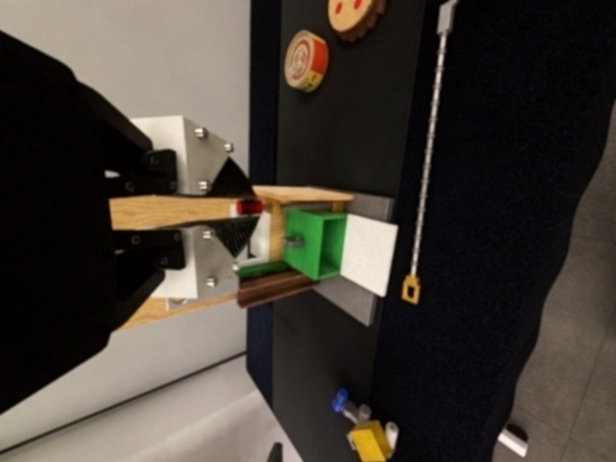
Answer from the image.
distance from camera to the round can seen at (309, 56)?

35 centimeters

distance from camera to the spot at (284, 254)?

38 centimeters

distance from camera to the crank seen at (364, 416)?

34 centimeters

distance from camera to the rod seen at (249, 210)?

25 centimeters

